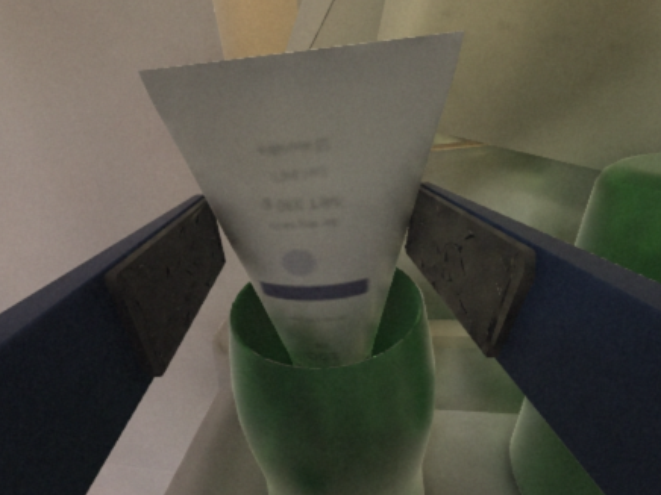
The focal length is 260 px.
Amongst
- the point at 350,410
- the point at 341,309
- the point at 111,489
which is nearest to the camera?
the point at 350,410

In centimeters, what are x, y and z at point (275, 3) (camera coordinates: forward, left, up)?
(14.2, 3.2, 13.3)

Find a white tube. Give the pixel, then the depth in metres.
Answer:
(293, 221), 0.082 metres

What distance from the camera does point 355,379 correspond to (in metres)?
0.086

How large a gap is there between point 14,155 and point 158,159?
13.4cm

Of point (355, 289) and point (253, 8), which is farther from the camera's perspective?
point (253, 8)

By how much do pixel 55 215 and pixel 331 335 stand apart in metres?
0.286

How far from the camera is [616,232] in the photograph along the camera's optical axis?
0.343 feet

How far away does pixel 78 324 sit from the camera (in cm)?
3.5

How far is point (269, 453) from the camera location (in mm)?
101

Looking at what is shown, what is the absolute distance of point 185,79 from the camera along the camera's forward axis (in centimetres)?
5.9

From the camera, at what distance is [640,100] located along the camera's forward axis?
0.453 ft

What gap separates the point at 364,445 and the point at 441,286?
0.064 metres

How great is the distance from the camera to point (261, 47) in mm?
150

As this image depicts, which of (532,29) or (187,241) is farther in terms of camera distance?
(532,29)

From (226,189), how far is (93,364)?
2.07 inches

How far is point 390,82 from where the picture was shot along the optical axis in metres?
0.063

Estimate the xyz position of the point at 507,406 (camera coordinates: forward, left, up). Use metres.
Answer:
(0.223, -0.141, -0.130)
